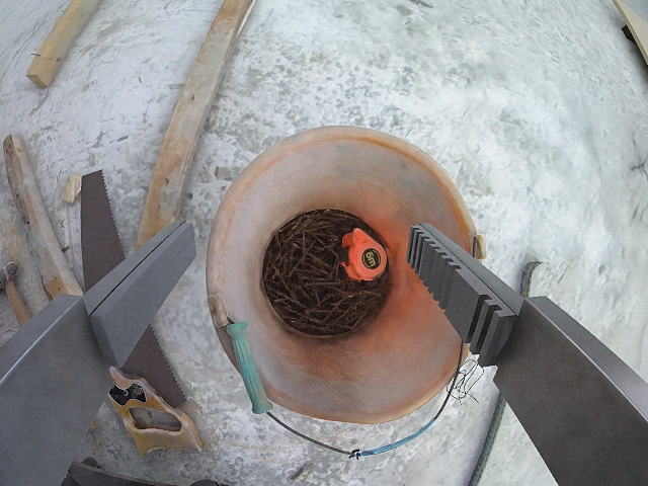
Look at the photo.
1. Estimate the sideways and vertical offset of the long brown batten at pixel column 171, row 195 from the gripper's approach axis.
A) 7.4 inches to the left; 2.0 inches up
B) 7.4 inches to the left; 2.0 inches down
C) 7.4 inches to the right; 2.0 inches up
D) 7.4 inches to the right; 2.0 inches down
B)
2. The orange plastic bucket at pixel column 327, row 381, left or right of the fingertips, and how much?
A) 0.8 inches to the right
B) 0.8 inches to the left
A)
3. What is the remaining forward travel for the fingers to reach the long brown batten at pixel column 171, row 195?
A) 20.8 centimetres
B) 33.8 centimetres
B)
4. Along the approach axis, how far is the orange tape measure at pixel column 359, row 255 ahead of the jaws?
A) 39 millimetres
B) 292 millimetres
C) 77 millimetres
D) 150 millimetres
B)
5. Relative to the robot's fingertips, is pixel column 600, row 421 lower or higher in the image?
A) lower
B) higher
A)
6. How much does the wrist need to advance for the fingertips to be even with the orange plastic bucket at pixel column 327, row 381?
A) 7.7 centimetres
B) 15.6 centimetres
B)
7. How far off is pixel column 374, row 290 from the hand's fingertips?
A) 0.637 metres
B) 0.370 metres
B)
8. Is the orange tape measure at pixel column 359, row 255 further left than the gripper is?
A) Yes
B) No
B)
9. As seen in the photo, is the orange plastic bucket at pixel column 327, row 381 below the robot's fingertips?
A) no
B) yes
B)
